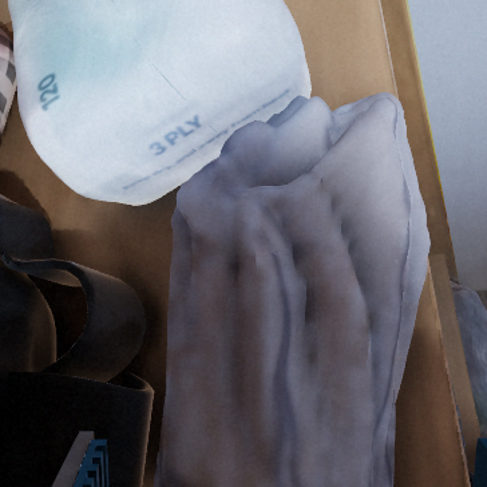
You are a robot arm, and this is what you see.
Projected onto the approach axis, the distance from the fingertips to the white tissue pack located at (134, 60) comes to 6.3 cm.
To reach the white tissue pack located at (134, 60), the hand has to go left.
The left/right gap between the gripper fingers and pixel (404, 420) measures 3.9 cm right.
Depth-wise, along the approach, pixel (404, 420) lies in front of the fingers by 2.7 cm.
